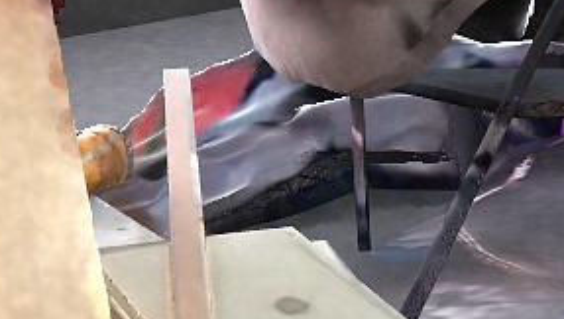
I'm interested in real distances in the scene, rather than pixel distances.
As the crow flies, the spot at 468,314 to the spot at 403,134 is 0.60 metres.
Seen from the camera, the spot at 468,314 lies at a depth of 2.95 metres.
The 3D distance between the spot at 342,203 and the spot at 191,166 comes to 1.87 metres.
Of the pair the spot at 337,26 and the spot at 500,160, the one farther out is the spot at 500,160.
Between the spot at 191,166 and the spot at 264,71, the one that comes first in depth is the spot at 191,166.
